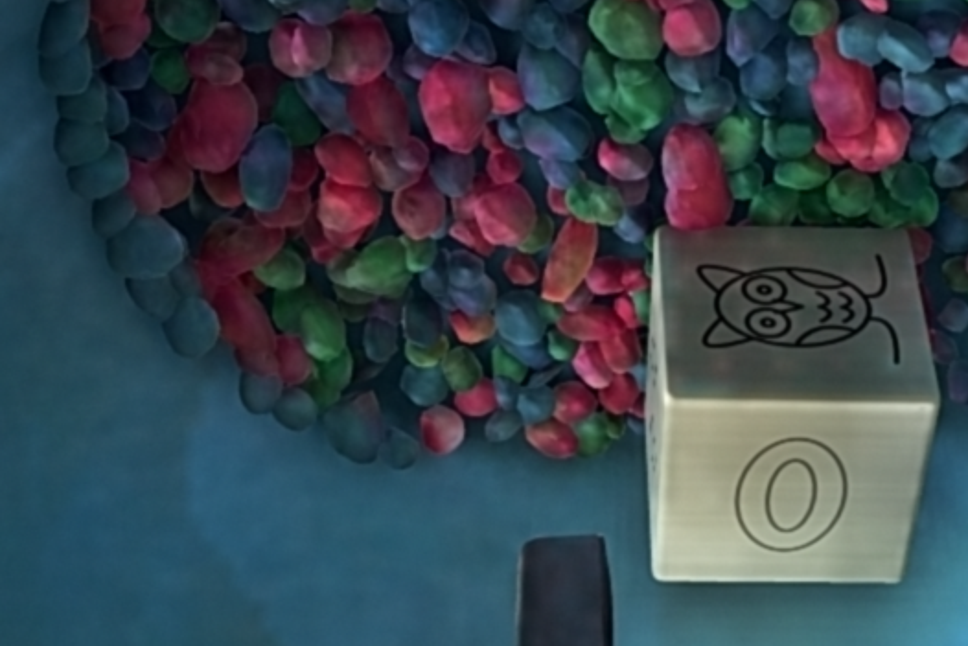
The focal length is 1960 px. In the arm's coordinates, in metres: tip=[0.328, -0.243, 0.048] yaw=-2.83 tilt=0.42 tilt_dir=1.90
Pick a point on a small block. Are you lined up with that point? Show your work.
Small block: at (827, 392)
Where the gripper would land: (781, 131)
Gap right in the picture ≈ 0.003 m
Gap up in the picture ≈ -0.010 m
Picture right, in the arm's axes = (cos(yaw), sin(yaw)) = (cos(-2.83), sin(-2.83)) = (-0.952, -0.307)
Picture up, in the arm's axes = (-sin(yaw), cos(yaw)) = (0.307, -0.952)
Move = gap right × picture right + gap up × picture up = 0.003 × (-0.952, -0.307) + (-0.010) × (0.307, -0.952) = (-0.006, 0.009) m
New position = tip + move = (0.328, -0.243) + (-0.006, 0.009) = (0.322, -0.234) m
Distance to move = √((-0.006)² + 0.009²) = 0.011 m
Lined up (within 0.02 m)? 0.011 < 0.02, so yes
